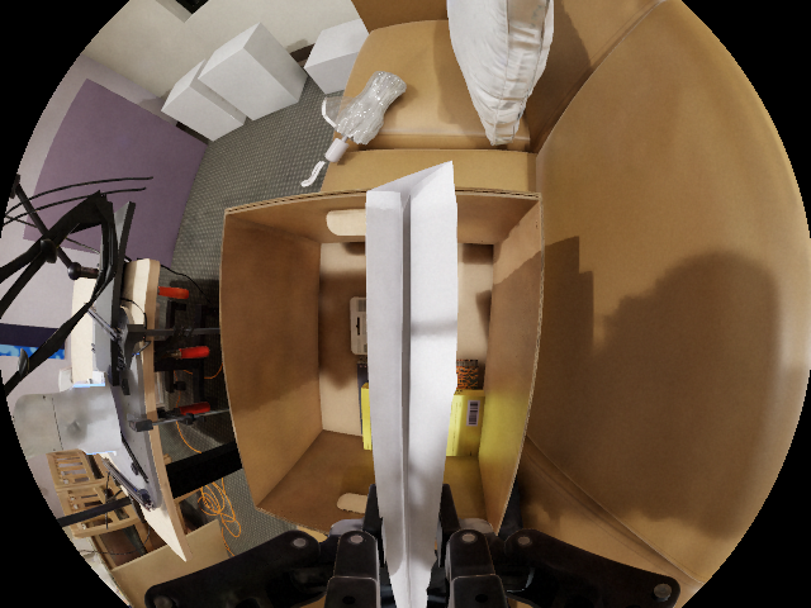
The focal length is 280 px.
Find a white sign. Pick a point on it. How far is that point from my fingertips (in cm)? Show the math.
Where the fingertips would meet: pixel (409, 500), depth ≈ 11.0 cm
White sign: pixel (411, 352), depth ≈ 9.8 cm
Ahead = object depth - fingertip depth = 9.8 - 11.0 = -1.2 cm
Right of the fingertips ≈ 0.0 cm
Down from the fingertips ≈ -7.5 cm
Total distance = √(ahead² + right² + down²) = √((-1.2)² + 0.0² + (-7.5)²) = 7.6 cm
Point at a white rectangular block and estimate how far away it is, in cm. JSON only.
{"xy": [254, 77], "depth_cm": 100.5}
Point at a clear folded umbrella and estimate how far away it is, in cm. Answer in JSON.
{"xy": [368, 119], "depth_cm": 50.9}
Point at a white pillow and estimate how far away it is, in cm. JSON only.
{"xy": [484, 37], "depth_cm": 26.8}
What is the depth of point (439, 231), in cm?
9.1
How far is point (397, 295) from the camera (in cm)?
9.7
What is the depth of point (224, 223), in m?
0.251
